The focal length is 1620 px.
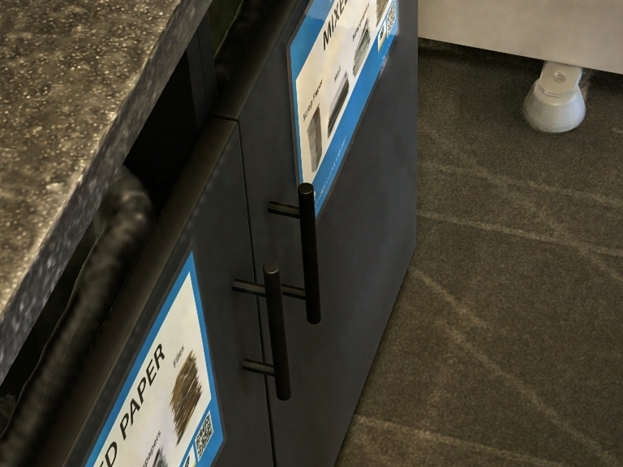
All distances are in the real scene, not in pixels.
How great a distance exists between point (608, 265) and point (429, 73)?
388 mm

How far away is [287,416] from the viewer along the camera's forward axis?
1412 millimetres

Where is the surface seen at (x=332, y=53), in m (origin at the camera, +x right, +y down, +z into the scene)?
(0.017, -0.144, 1.287)

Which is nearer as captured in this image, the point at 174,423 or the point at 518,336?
the point at 174,423

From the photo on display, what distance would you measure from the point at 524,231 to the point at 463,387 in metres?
0.240

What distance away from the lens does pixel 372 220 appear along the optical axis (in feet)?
5.201

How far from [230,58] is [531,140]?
0.898 metres

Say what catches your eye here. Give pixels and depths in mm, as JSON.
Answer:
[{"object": "cabinet door", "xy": [135, 407], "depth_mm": 1006}]

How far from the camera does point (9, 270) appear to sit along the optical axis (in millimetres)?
773

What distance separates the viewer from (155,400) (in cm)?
104.0

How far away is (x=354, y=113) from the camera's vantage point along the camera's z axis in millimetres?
1400

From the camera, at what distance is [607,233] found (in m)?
1.908

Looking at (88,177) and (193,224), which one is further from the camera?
(193,224)

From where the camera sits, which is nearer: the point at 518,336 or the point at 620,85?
the point at 518,336

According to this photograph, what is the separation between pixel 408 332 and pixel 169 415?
778 millimetres

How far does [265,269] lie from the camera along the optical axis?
113.4 centimetres

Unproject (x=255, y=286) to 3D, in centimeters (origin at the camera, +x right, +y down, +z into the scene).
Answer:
(-4.0, 3.8, 115.7)

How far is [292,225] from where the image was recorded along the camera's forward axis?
50.81 inches
